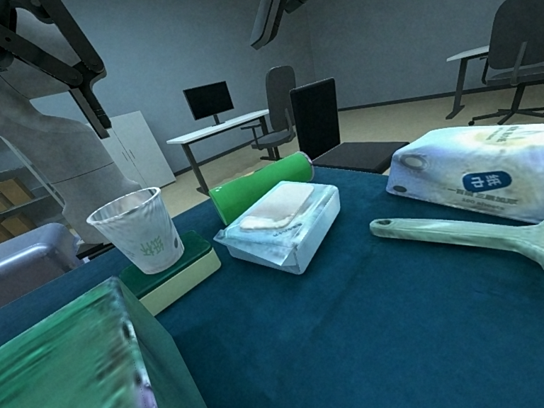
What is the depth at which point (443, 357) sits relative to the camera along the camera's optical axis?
0.139 metres

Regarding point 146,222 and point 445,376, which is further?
point 146,222

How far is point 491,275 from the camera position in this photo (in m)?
0.176

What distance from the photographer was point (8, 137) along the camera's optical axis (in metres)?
0.325

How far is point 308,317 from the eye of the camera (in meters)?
0.185

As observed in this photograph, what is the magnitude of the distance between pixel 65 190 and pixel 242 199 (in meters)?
0.338

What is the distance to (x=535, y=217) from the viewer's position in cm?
20.6

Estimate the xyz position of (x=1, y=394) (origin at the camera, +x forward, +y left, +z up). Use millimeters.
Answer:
(97, 131, -93)

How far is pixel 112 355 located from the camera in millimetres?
99

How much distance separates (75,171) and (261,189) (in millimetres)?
344

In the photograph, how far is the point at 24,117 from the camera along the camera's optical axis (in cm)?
32.0

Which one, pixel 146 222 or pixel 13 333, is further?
pixel 13 333

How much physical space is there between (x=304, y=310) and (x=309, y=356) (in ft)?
0.126

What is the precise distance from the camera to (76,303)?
14.1 cm

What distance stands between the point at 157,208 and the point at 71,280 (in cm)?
27.7

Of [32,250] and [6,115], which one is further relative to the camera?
[32,250]

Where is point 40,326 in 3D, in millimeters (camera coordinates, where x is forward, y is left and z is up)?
(130, 150, -80)

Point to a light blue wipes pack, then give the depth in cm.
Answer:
(298,220), 23.9 cm

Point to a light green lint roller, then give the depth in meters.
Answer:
[433,230], 0.208 meters
